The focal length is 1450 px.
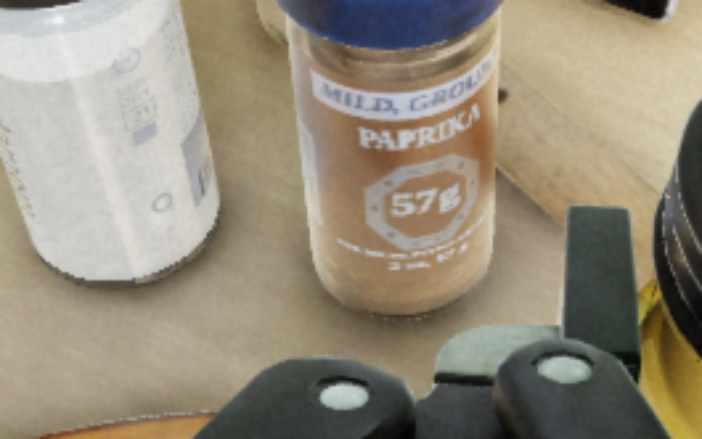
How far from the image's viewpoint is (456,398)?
0.424 feet

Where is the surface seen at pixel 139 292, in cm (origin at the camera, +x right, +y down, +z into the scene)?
(-5.1, 1.8, 36.4)

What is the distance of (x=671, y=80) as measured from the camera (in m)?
0.399

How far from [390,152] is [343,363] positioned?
18.3 cm

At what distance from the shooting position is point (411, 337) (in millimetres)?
349

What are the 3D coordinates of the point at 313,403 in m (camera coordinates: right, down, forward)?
(-0.003, 0.015, 0.119)

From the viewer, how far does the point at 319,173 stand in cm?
32.2

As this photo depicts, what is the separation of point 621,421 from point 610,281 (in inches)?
1.29

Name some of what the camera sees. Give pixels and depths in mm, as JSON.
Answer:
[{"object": "paprika jar", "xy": [361, 122], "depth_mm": 300}]

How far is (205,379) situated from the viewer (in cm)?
34.6

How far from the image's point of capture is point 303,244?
370 mm

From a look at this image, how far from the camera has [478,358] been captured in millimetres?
135

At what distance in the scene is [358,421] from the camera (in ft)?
0.379

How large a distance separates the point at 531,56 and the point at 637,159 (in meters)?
0.049
